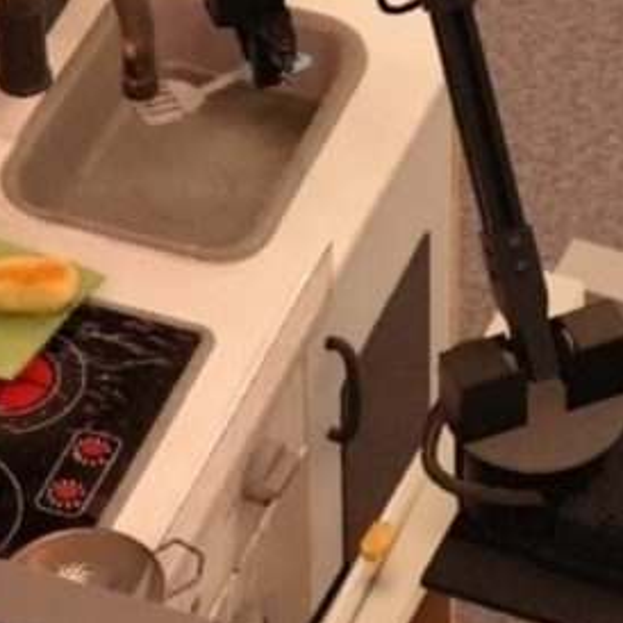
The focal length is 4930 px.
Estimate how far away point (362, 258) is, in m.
3.119
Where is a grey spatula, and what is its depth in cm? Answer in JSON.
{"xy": [187, 92], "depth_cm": 311.4}
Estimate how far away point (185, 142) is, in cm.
321.2
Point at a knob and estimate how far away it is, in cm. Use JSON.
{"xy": [271, 476], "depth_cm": 298.9}
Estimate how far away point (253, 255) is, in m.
3.045
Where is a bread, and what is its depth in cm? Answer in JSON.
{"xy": [7, 294], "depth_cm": 298.4}
